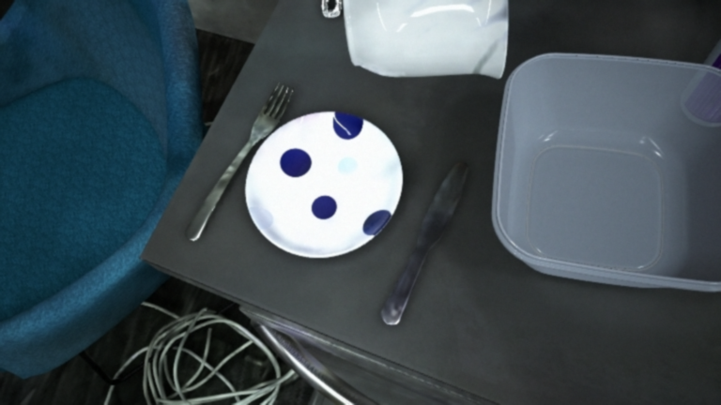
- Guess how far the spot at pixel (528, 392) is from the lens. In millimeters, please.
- 447 millimeters
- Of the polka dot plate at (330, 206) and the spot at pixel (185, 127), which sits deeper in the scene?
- the spot at pixel (185, 127)
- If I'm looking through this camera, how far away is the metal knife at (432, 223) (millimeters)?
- 505 millimeters
